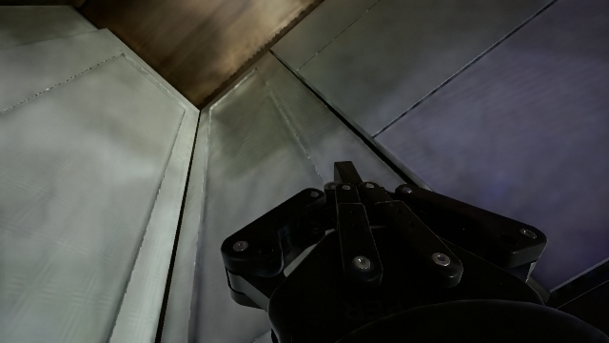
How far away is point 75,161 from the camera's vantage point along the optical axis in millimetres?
286

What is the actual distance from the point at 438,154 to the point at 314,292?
0.510 feet

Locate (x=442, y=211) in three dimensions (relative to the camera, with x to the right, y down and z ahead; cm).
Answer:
(6.4, 1.9, 10.8)

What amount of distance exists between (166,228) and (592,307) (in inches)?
15.43

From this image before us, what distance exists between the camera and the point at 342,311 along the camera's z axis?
2.57 inches

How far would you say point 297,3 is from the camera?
29.79 inches

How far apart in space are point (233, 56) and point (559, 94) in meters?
0.83

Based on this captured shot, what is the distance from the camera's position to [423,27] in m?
0.29

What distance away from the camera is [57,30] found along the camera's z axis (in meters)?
0.43

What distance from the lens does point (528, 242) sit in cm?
8.5

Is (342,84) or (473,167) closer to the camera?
(473,167)

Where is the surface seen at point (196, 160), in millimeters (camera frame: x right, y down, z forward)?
(-227, -23, 486)

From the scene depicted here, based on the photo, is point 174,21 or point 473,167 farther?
point 174,21

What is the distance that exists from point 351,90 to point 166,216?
0.32 metres

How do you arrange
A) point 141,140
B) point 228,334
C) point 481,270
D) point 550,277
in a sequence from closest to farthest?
point 481,270
point 550,277
point 228,334
point 141,140

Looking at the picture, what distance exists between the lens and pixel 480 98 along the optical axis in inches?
7.34

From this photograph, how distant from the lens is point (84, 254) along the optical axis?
23.2 centimetres
